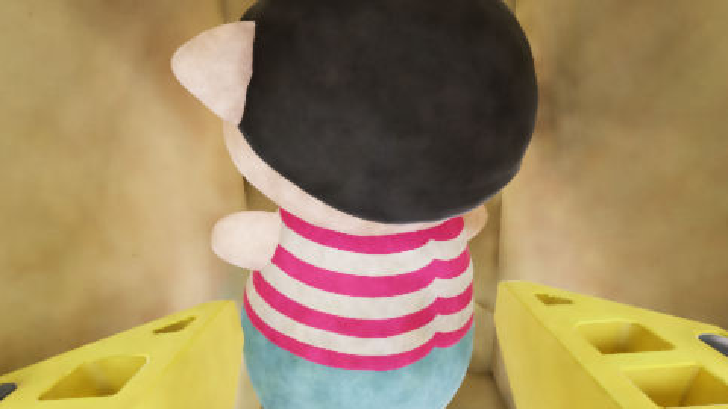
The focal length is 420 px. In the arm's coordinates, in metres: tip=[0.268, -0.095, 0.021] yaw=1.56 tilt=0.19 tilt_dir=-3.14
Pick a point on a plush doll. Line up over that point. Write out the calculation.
Plush doll: pixel (316, 78)
Where the gripper would land: (370, 234)
Gap right in the image ≈ -0.011 m
Gap up in the image ≈ 0.048 m
Image right, in the arm's axes = (cos(yaw), sin(yaw)) = (cos(1.56), sin(1.56)) = (0.011, 1.000)
Image up, in the arm's axes = (-sin(yaw), cos(yaw)) = (-1.000, 0.011)
Move = gap right × image right + gap up × image up = -0.011 × (0.011, 1.000) + 0.048 × (-1.000, 0.011) = (-0.048, -0.010) m
New position = tip + move = (0.268, -0.095) + (-0.048, -0.010) = (0.220, -0.105) m
Distance to move = √((-0.048)² + (-0.010)²) = 0.049 m
Lined up before the move (within 0.02 m)? 0.049 ≥ 0.02, so no
